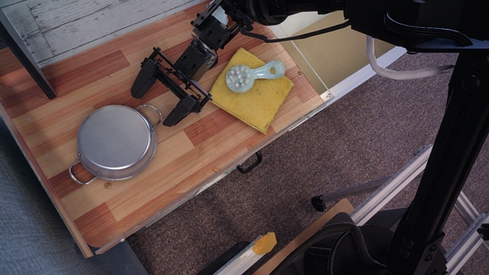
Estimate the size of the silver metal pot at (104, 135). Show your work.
Physical size ≈ 9.4 cm
Opposite edges: (114, 105), (116, 180)
Apparent size = √((116 − 114)² + (180 − 105)²) = 75 px
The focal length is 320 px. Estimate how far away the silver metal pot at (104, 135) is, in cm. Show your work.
Distance = focal length × physical size ÷ apparent size = 320 × 9.4 ÷ 75 = 40.1 cm
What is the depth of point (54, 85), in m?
0.424
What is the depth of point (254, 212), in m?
0.972
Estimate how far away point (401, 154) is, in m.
1.167
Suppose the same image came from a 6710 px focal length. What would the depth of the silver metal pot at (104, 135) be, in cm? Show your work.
Distance = focal length × physical size ÷ apparent size = 6710 × 9.4 ÷ 75 = 841.0 cm
